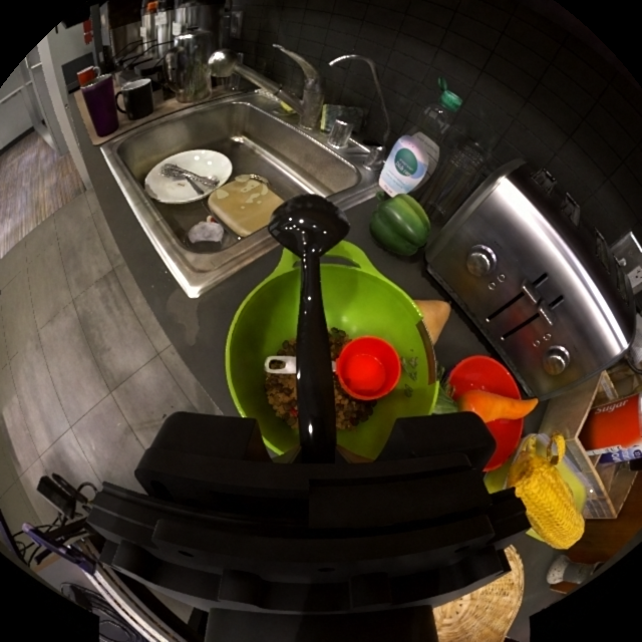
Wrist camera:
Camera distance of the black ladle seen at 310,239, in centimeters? 17.2cm
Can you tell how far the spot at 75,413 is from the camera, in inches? 33.4in
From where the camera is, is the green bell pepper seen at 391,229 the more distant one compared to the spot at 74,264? no
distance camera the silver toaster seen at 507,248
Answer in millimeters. 261mm
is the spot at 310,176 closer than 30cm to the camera no
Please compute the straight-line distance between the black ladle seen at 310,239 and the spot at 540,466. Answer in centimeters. 30.8cm
